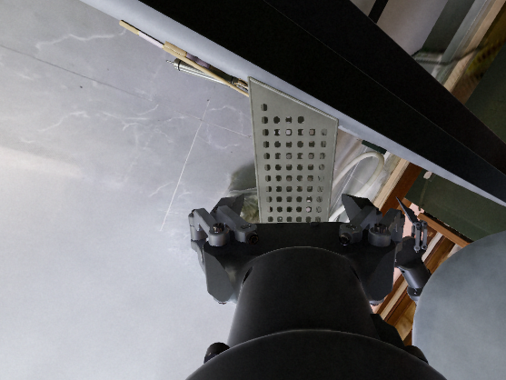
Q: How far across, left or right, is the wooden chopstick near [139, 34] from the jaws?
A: 218 mm left.
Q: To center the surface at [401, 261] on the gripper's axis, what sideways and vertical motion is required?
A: Needs 230 mm right and 217 mm down to point at the surface at [401, 261].
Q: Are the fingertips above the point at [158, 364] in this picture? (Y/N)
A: Y.
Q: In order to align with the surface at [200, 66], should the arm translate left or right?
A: Left, judging by the image.
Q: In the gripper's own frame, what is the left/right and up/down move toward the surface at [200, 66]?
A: To center the surface at [200, 66] on the tool axis, the gripper moves 133 mm left and 140 mm up.
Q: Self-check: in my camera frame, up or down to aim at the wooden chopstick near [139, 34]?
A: Up, in the camera frame.
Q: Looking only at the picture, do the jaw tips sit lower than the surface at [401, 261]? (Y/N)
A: N.
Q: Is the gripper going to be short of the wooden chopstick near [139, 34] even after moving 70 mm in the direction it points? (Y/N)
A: Y
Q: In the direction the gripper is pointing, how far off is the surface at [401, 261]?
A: 239 mm.
